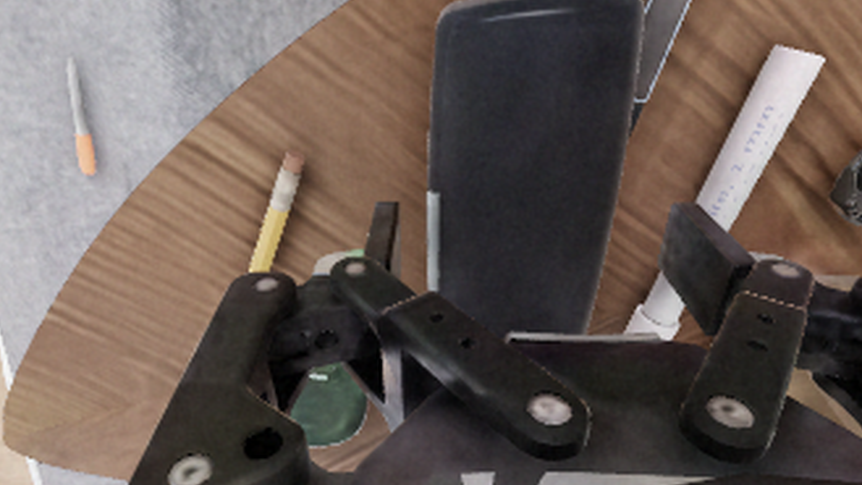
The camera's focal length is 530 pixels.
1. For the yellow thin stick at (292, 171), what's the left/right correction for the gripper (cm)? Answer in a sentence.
Relative to the jaws, the side-to-side position of the yellow thin stick at (292, 171) is 8.0 centimeters left.
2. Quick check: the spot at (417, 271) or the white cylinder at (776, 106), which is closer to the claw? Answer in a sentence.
Of the spot at (417, 271) and the white cylinder at (776, 106), the one with less distance to the fingertips is the spot at (417, 271).
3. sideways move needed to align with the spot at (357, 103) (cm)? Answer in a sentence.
The lateral shift required before the jaws line up with the spot at (357, 103) is 5.6 centimeters left.
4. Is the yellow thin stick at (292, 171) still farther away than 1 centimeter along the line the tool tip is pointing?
Yep.
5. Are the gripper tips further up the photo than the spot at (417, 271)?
Yep.
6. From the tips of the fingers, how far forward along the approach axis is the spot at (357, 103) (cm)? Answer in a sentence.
Looking down the gripper's axis, the fingertips are behind the spot at (357, 103) by 3.1 centimeters.
